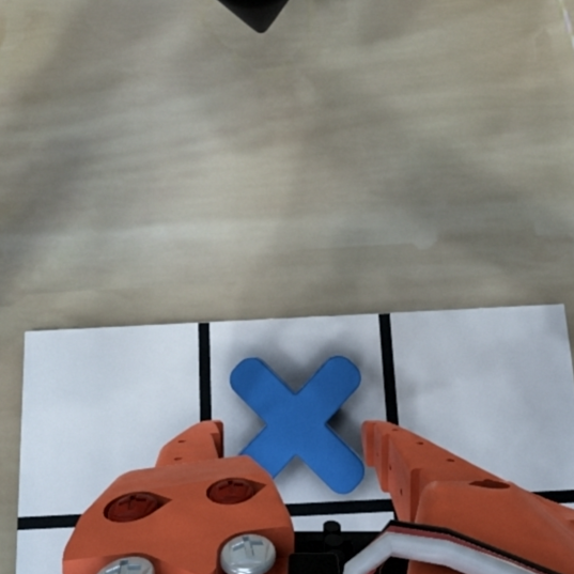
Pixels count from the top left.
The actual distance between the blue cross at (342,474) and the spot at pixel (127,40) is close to 16.7 cm.
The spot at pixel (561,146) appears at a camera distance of 14.7 cm.
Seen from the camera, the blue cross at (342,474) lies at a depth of 12.5 cm.
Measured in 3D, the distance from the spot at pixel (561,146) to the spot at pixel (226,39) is 12.6 cm.
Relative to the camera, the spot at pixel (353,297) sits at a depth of 14.3 cm.
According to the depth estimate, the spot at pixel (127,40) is 15.8 cm from the camera.
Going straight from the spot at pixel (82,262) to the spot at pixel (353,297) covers 9.3 cm.
